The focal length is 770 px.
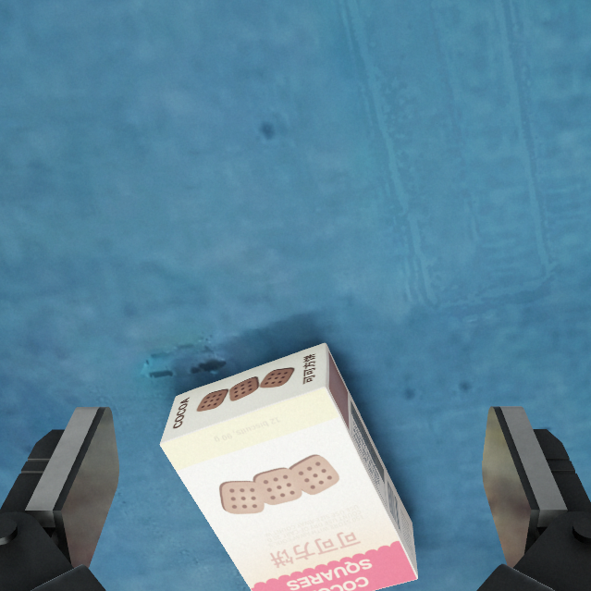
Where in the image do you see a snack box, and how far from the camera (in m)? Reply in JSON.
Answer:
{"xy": [253, 476], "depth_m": 0.434}

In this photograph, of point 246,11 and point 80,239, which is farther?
point 80,239

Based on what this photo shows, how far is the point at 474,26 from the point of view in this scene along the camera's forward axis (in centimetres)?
37.1

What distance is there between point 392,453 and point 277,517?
86 mm

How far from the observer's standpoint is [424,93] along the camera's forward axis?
0.39 metres

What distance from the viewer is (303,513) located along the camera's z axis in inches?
17.45

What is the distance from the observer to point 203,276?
17.13 inches

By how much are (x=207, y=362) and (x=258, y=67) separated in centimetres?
17.2

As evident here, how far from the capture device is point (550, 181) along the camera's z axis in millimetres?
402

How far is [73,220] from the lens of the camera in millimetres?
424

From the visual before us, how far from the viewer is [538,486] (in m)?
0.14

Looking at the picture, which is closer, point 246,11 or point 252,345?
point 246,11

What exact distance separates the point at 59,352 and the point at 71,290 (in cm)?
4.3

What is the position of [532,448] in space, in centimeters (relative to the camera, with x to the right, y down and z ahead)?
(4.8, 3.1, 15.5)

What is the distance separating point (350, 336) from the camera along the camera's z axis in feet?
1.47

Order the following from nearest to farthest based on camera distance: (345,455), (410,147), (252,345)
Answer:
(410,147) → (345,455) → (252,345)

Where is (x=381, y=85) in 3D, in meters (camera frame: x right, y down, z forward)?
(0.043, -0.104, 0.385)

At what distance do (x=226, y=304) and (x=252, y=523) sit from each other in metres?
0.13
